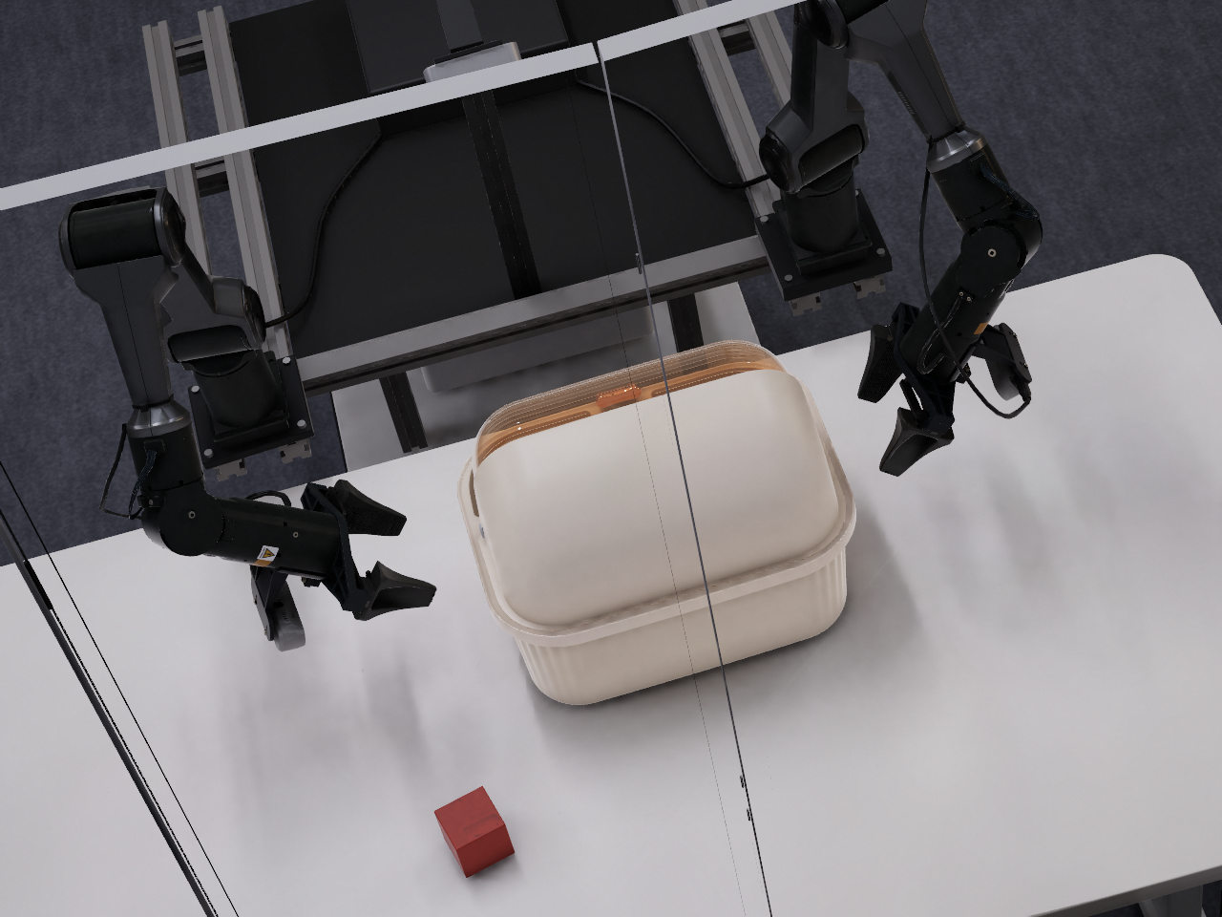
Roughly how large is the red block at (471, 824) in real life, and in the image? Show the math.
True span ≈ 6.7 cm
Endpoints: (457, 798), (492, 864)
Span in the image = √((492 - 457)² + (864 - 798)²) = 75 px
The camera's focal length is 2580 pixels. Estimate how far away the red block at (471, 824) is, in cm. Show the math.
Distance from the camera = focal length × true span / span in the image = 2580 × 6.7 / 75 = 230.5 cm
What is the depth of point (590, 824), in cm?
232.9
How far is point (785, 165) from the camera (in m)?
2.494
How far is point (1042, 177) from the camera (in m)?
3.813
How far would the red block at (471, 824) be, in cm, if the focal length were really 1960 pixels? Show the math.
Distance from the camera = focal length × true span / span in the image = 1960 × 6.7 / 75 = 175.1 cm
